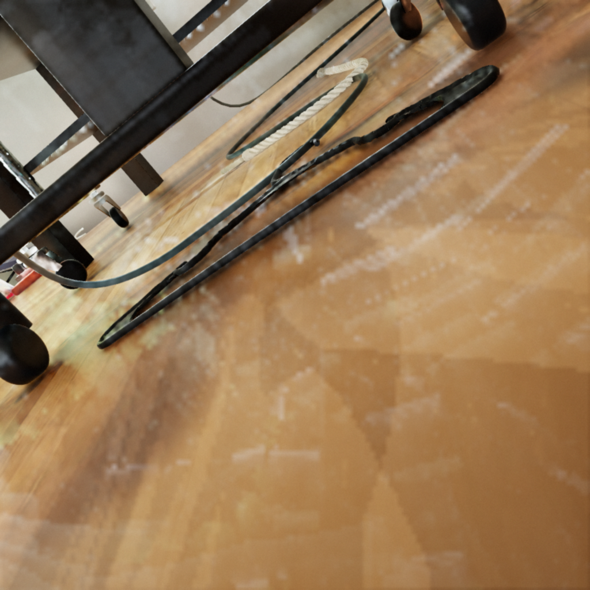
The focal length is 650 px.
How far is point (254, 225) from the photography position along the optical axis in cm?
58.4

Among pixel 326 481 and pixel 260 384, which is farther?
pixel 260 384

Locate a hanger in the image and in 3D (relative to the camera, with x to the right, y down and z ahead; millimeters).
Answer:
(479,77), at (133, -157, 466)

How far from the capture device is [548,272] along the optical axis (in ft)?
0.737

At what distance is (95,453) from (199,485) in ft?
0.455

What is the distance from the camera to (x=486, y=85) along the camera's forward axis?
44.4 cm

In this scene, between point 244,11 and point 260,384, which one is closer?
point 260,384

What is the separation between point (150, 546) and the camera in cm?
25.4

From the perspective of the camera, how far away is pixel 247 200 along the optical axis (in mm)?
701

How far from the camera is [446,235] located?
30.2cm

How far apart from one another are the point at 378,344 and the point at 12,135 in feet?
6.659

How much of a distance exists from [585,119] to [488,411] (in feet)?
0.596

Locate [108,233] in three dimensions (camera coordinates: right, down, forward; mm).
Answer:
(-457, -151, 1581)

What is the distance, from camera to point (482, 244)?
0.272m

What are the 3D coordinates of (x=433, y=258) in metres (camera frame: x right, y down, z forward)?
(0.063, -0.017, 0.292)

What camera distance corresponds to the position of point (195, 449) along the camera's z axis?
297mm

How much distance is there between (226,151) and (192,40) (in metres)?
0.230

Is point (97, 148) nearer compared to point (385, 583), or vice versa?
point (385, 583)

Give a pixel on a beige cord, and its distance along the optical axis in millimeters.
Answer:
(360, 62), 902 millimeters
